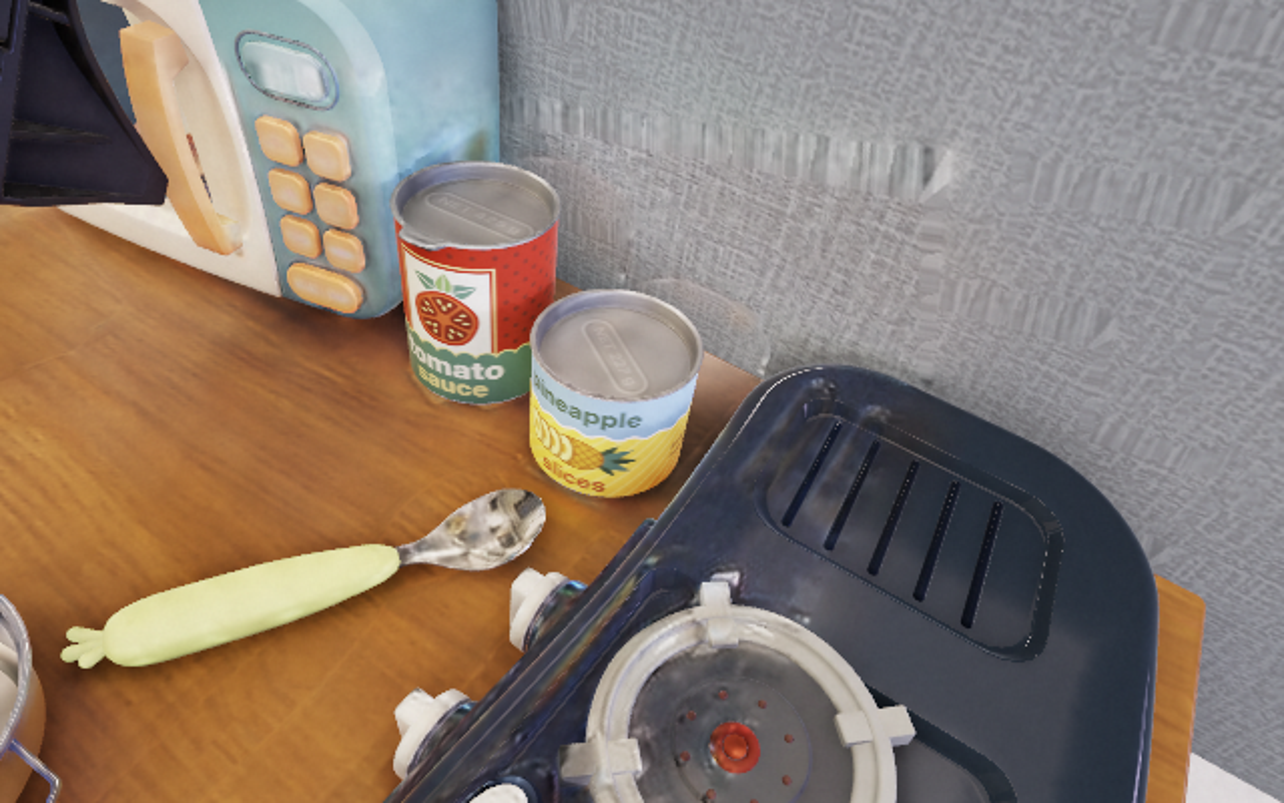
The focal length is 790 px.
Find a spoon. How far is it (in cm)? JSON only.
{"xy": [137, 643], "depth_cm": 24.2}
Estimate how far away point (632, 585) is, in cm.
24.0
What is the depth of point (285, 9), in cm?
27.8
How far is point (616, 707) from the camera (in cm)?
21.1
